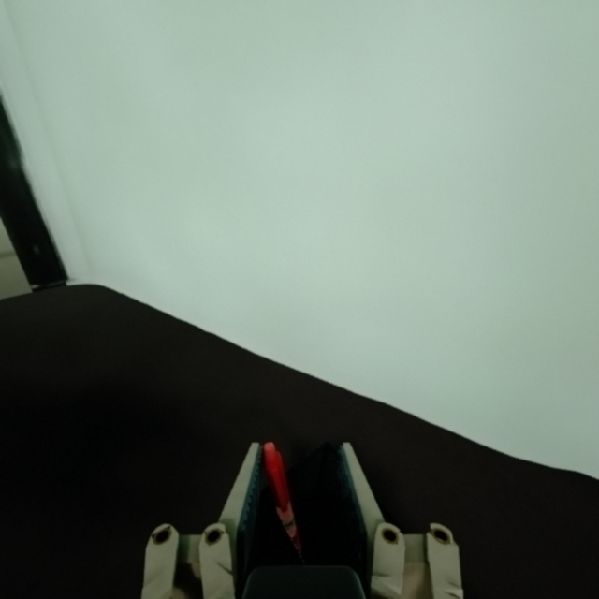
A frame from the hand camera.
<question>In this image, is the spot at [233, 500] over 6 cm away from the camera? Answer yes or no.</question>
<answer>yes</answer>
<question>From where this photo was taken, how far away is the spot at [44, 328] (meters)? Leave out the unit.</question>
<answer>0.450</answer>
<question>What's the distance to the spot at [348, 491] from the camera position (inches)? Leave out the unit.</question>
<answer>4.7</answer>
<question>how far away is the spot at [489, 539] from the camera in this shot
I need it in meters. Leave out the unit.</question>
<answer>0.233</answer>
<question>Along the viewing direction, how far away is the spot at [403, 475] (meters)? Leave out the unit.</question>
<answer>0.277</answer>
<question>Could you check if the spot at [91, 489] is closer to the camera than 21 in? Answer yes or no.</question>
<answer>yes</answer>
